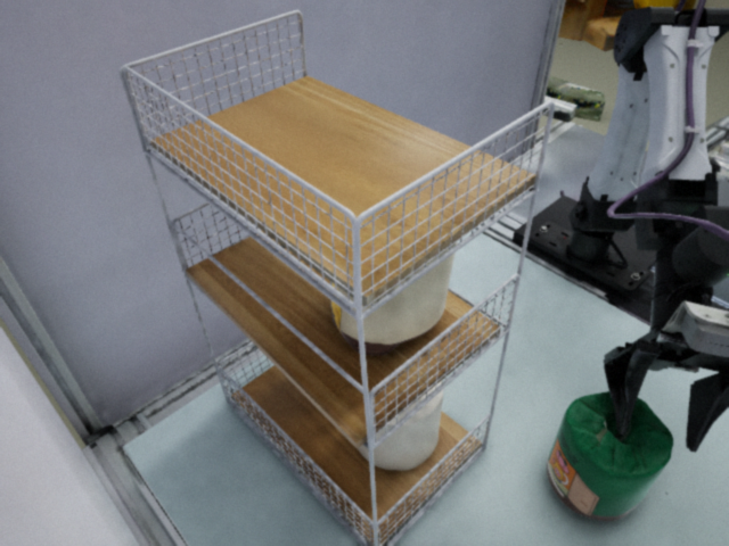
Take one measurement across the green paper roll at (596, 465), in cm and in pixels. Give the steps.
Physical span ~ 15.5 cm
Opposite edges: (568, 508), (642, 399)
Apparent span = sqrt((642 - 568)**2 + (508 - 399)**2) = 132 px
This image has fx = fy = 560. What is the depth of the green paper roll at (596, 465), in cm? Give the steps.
Distance from the camera = focal length * physical span / apparent span = 560 * 15.5 / 132 = 65.8 cm
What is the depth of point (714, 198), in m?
0.624
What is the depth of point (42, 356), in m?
0.672
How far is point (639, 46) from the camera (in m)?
0.691
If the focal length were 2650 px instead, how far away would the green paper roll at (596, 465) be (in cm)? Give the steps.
Distance from the camera = focal length * physical span / apparent span = 2650 * 15.5 / 132 = 311.2 cm
